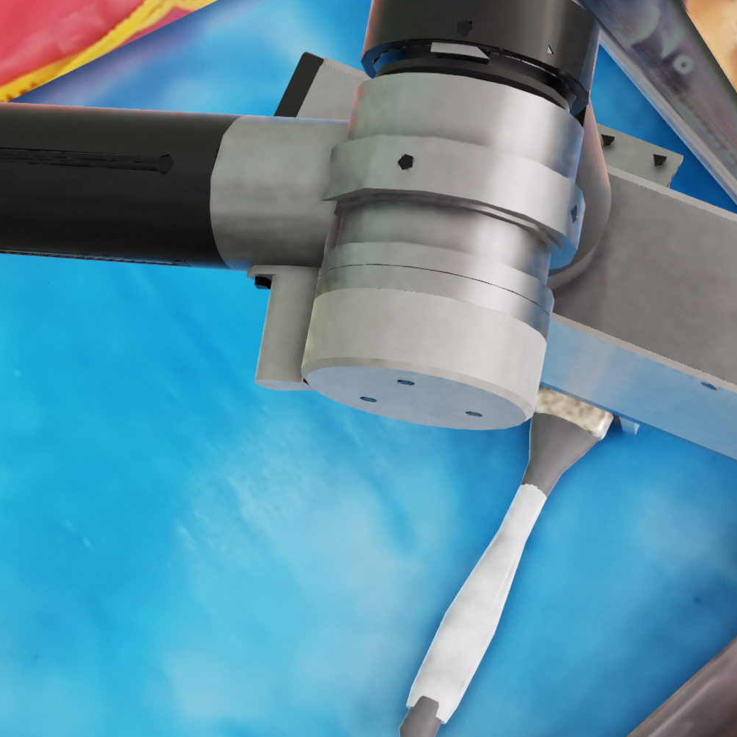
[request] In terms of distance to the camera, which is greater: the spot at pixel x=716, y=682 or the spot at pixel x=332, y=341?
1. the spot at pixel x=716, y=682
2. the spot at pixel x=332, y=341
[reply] 1. the spot at pixel x=716, y=682
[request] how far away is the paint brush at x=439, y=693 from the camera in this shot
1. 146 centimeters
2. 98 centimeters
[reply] 2. 98 centimeters
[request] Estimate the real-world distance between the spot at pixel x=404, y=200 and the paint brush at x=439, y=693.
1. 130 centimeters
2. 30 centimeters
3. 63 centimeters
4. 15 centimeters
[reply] 2. 30 centimeters
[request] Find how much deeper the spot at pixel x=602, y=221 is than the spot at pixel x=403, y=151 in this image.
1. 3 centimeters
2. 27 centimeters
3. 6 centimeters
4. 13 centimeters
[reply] 4. 13 centimeters
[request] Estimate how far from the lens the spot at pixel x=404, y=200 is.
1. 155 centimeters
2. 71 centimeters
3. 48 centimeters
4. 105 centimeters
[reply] 2. 71 centimeters
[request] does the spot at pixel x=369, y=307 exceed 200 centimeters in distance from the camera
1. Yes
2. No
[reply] 2. No
